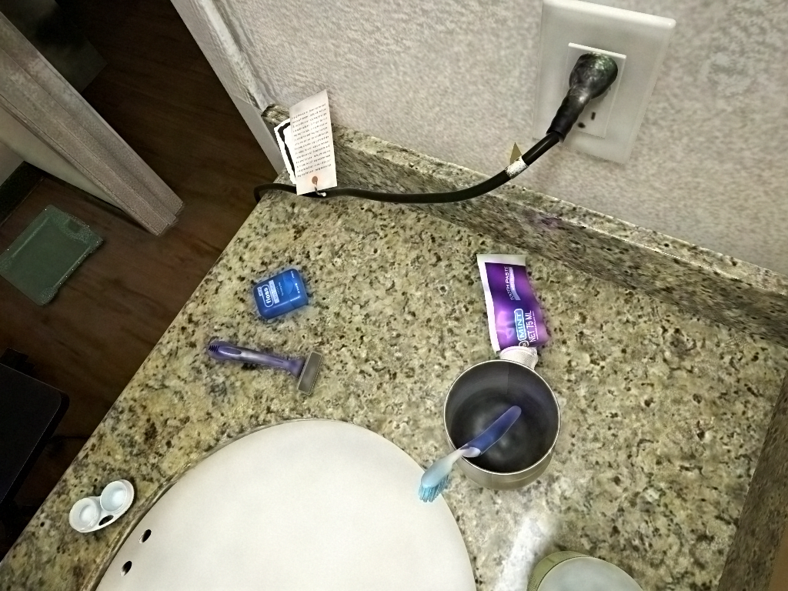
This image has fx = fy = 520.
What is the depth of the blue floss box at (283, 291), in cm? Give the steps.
Physical span ≈ 5.2 cm
Endpoints: (256, 303), (303, 284)
Span in the image = √((303 - 256)² + (303 - 284)²) = 51 px
Distance from the camera = focal length × physical span / span in the image = 520 × 5.2 / 51 = 53.0 cm
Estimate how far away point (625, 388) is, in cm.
45.0
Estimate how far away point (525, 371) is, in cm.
37.2
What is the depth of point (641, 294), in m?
0.481
